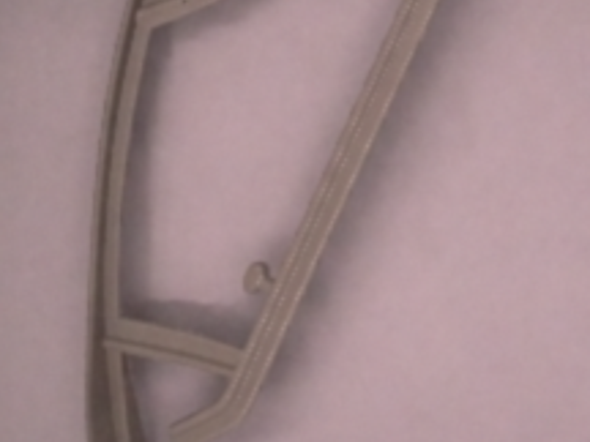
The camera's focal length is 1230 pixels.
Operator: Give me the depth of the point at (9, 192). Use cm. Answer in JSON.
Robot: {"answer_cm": 42.5}
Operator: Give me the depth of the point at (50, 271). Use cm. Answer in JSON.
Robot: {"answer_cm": 42.1}
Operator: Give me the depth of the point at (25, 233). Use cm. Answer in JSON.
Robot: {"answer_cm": 42.4}
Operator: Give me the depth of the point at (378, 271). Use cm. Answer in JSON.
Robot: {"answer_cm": 37.7}
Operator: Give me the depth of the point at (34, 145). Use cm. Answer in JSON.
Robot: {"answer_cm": 42.0}
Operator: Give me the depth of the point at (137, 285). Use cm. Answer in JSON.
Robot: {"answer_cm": 40.9}
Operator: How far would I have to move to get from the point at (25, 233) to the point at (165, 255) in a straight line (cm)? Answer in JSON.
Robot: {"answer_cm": 5.3}
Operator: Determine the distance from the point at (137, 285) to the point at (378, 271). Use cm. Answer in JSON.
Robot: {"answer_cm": 8.4}
